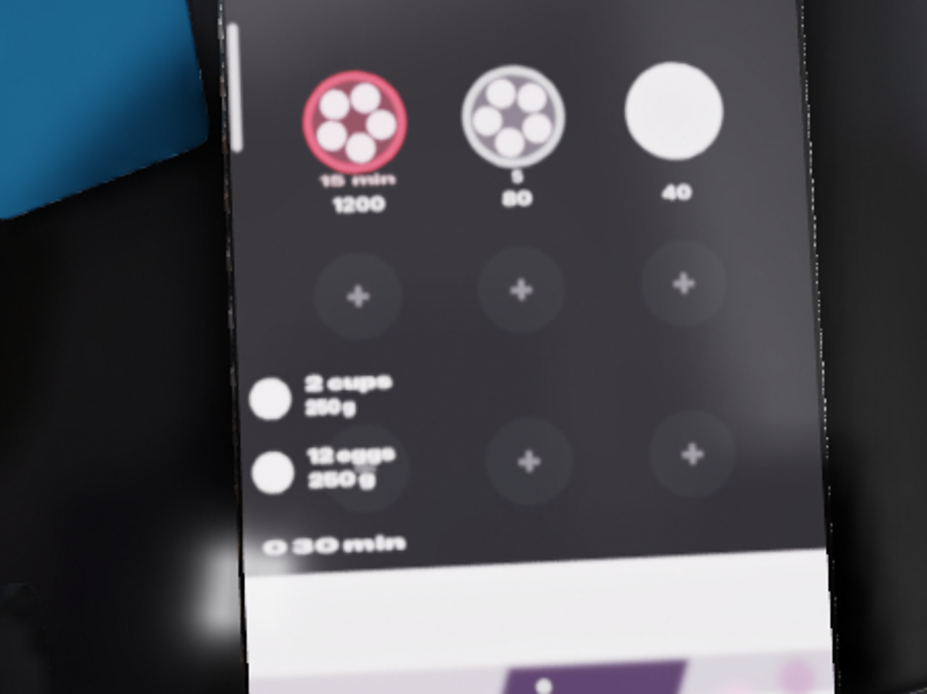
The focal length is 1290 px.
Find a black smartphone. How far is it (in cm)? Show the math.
Position in the image: (459, 304)
Edges: (232, 392), (821, 371)
Size in pixels = √((821 − 232)² + (392 − 371)²) = 589 px
Actual size ≈ 7.1 cm
Depth = focal length × actual size / size in pixels = 1290 × 7.1 / 589 = 15.6 cm
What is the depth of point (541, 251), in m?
0.156
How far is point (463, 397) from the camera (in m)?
0.155
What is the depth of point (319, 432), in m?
0.154
